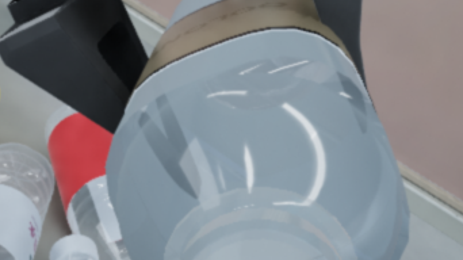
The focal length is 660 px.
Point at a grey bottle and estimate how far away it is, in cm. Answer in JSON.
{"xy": [289, 141], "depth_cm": 12.3}
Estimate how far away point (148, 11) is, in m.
0.656
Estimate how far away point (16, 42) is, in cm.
16.9
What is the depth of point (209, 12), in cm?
19.8
